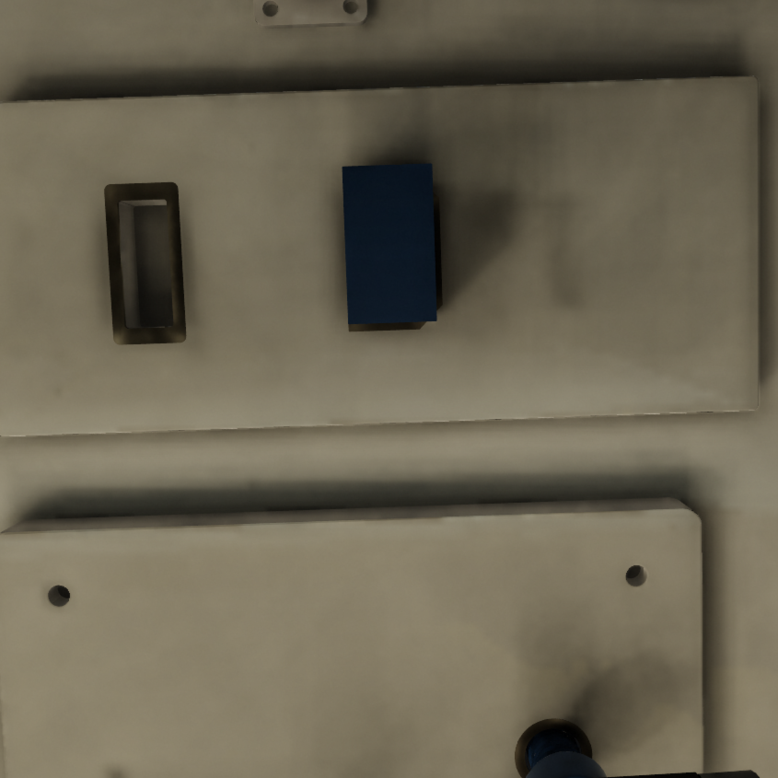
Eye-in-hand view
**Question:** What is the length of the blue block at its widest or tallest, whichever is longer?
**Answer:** Roughly 2.1 centimetres

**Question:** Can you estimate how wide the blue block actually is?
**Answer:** Roughly 1.2 centimetres

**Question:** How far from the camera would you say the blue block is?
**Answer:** Roughly 13.0 centimetres

